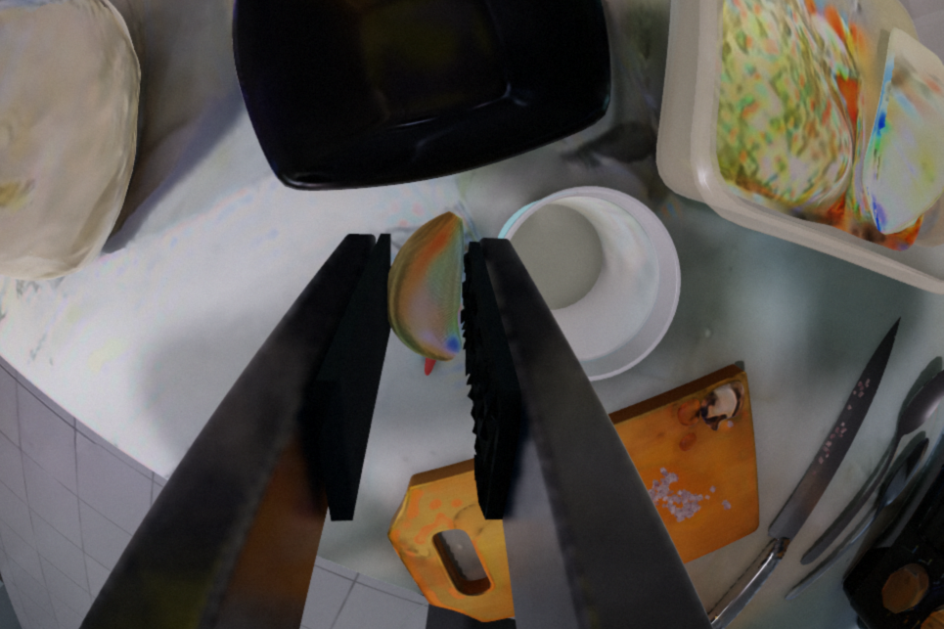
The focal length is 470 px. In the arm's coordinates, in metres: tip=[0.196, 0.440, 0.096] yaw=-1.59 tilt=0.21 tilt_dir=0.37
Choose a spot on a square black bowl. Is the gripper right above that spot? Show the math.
Square black bowl: pixel (393, 73)
Spot straight below the gripper: (455, 233)
Offset right in the image: about -0.034 m
Offset up in the image: about 0.081 m
Image right, in the arm's axes = (cos(yaw), sin(yaw)) = (cos(-1.59), sin(-1.59)) = (-0.019, -1.000)
Image up, in the arm's axes = (-sin(yaw), cos(yaw)) = (1.000, -0.019)
Move = offset right * image right + offset up * image up = -0.034 * (-0.019, -1.000) + 0.081 * (1.000, -0.019) = (0.082, 0.032) m
Goal = tip + move = (0.196, 0.440) + (0.082, 0.032) = (0.278, 0.472) m
Distance to move = sqrt(0.082^2 + 0.032^2) = 0.088 m
Lined up (within 0.02 m)? 0.088 >= 0.02, so no
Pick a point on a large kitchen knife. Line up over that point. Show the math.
Large kitchen knife: pixel (762, 572)
Spot straight below the gripper: (455, 233)
Offset right in the image: about 0.247 m
Offset up in the image: about -0.237 m
Image right, in the arm's axes = (cos(yaw), sin(yaw)) = (cos(-1.59), sin(-1.59)) = (-0.019, -1.000)
Image up, in the arm's axes = (-sin(yaw), cos(yaw)) = (1.000, -0.019)
Move = offset right * image right + offset up * image up = 0.247 * (-0.019, -1.000) + (-0.237) * (1.000, -0.019) = (-0.242, -0.242) m
Goal = tip + move = (0.196, 0.440) + (-0.242, -0.242) = (-0.046, 0.198) m
Distance to move = sqrt((-0.242)^2 + (-0.242)^2) = 0.342 m
Lined up before the move (within 0.02 m)? 0.342 >= 0.02, so no
